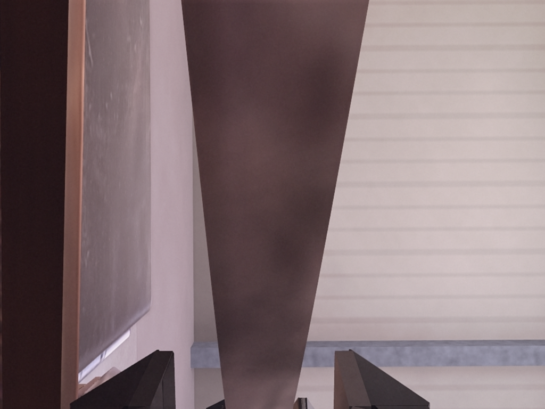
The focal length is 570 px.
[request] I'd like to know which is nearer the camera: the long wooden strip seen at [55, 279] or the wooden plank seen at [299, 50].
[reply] wooden plank
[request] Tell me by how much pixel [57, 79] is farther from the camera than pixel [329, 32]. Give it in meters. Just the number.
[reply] 0.197
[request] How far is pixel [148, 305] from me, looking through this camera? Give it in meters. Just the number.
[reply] 0.727
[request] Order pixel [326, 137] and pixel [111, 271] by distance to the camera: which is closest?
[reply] pixel [326, 137]
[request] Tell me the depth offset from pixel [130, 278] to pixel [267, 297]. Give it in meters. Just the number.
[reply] -0.526
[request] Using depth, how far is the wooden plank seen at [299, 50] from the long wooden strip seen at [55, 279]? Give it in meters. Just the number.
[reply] 0.229
